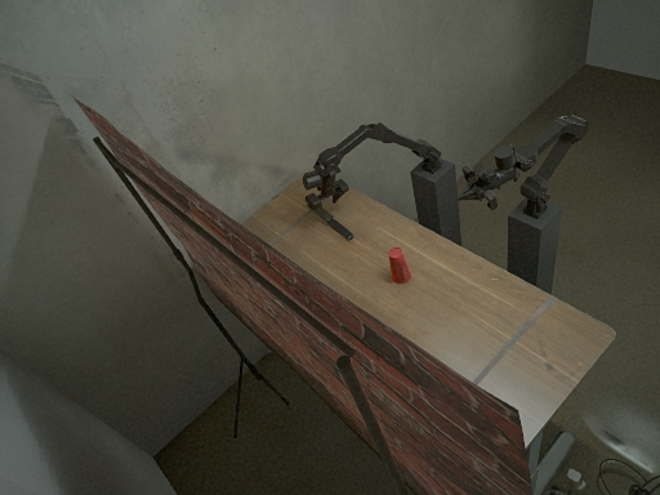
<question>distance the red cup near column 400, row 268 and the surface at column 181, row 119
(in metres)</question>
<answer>0.99 metres</answer>
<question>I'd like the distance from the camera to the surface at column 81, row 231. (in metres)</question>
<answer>1.83 metres</answer>
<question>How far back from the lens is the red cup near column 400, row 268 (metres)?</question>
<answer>1.81 metres</answer>
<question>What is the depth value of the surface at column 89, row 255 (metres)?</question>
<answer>1.89 metres</answer>
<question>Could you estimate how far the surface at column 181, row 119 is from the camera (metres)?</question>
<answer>1.90 metres</answer>
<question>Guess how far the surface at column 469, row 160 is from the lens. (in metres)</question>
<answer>3.39 metres</answer>
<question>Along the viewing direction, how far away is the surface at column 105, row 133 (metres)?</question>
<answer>1.49 metres</answer>
